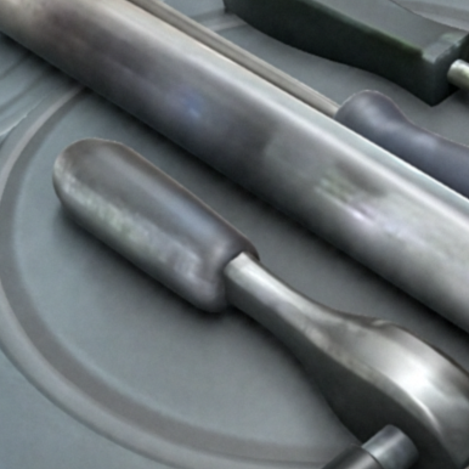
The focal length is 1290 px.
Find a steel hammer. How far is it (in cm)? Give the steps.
Pixel: (340, 176)
Endpoints: (219, 171), (274, 86)
Span in pixels = √((274 - 219)² + (171 - 86)²) = 101 px
Actual span ≈ 2.5 cm
Depth = focal length · actual span / span in pixels = 1290 · 2.5 / 101 = 31.9 cm
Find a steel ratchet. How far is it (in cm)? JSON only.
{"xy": [393, 397], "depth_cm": 25.2}
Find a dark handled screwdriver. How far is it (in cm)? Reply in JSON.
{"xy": [328, 6], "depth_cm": 35.8}
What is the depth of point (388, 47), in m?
0.35
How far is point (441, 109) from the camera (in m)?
0.35
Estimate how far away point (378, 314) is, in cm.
29.7
